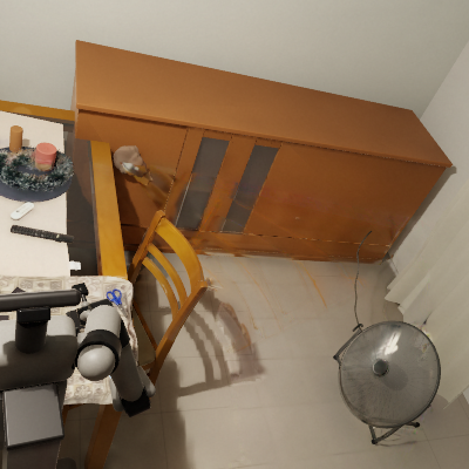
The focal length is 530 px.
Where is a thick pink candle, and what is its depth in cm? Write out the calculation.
Pixel: (48, 150)
Opposite edges: (43, 171), (47, 143)
Size in the image = √((47 − 43)² + (171 − 143)²) = 28 px
Actual size ≈ 12.2 cm
Distance from the camera = focal length × actual size ÷ size in the image = 530 × 12.2 ÷ 28 = 230.9 cm
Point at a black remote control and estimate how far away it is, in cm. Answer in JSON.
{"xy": [31, 230], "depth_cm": 203.7}
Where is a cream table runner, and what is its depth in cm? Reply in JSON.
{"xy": [45, 260], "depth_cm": 198.0}
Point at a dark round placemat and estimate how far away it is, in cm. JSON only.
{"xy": [0, 190], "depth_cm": 213.8}
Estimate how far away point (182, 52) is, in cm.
300.7
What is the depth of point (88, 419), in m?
2.365
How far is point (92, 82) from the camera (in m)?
2.556
